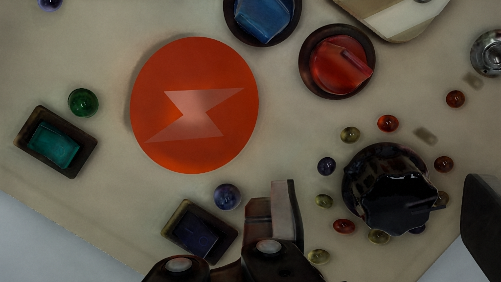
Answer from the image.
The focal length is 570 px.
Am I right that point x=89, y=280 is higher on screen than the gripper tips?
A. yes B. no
B.
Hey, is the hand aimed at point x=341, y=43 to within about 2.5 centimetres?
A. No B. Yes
A.
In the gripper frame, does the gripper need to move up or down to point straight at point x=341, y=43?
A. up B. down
A.
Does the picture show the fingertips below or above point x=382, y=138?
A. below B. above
A.
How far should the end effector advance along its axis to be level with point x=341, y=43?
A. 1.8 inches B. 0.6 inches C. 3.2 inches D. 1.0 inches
B.
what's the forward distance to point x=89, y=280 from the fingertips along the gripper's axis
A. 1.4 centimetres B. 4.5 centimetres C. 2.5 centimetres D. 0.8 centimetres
B.
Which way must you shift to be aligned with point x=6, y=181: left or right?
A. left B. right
A.
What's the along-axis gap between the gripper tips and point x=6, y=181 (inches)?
0.6 inches
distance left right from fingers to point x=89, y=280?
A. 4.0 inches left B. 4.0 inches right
A.
